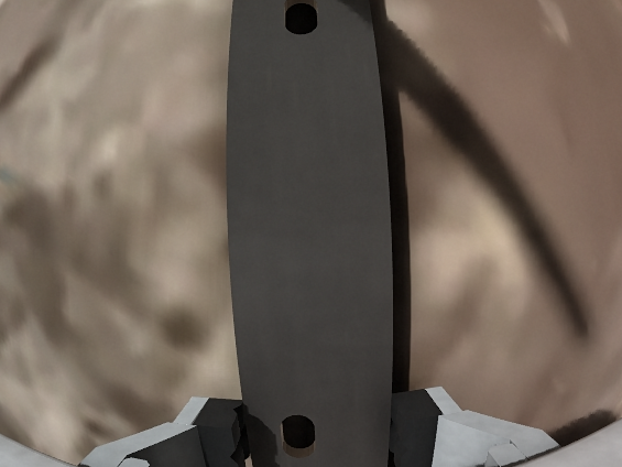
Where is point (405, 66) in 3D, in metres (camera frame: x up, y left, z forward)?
(0.052, -0.029, 0.090)

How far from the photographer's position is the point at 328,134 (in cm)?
7.6

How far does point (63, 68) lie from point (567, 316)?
21.0 centimetres

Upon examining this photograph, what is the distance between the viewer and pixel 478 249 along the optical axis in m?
0.091

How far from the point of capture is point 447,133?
0.090m

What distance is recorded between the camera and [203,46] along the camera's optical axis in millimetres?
90

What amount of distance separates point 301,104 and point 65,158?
84 mm

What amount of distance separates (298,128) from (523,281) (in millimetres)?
85

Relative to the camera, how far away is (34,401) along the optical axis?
0.301 ft

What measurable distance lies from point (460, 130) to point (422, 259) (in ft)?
0.136

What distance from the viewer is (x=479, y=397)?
0.092 metres

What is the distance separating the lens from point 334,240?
7.6 centimetres

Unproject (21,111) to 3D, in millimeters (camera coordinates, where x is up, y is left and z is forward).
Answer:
(48, 116, 89)

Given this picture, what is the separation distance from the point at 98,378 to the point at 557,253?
167 millimetres

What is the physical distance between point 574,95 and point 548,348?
9.7 centimetres

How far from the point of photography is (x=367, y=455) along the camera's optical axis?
7.6 centimetres

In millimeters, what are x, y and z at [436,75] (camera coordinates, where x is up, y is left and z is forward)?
(50, -40, 90)

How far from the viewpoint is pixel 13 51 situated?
8.8 cm
